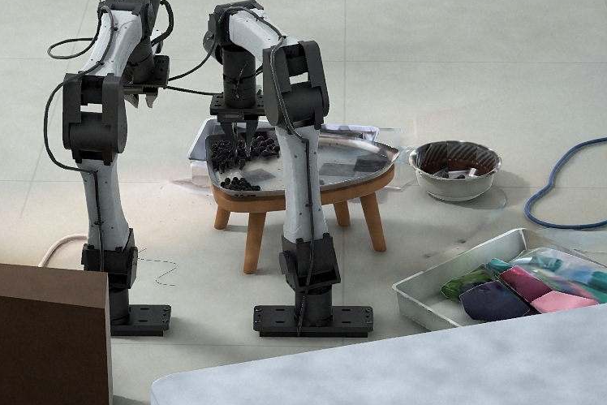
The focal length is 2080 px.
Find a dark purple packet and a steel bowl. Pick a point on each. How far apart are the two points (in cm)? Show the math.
Dark purple packet: at (497, 297), depth ~ 349.6 cm
Steel bowl: at (432, 161), depth ~ 397.9 cm
Gap across the image ~ 22.7 cm
Depth gap = 397.9 - 349.6 = 48.3 cm
Straight-line distance = sqrt(gap across the image**2 + depth gap**2) = sqrt(22.7**2 + 48.3**2) = 53.4 cm
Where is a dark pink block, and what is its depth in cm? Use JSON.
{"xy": [515, 280], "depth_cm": 351.8}
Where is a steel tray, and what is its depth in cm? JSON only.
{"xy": [344, 152], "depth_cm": 372.1}
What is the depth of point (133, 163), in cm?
406.1
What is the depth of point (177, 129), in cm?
420.1
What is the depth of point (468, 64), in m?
4.474
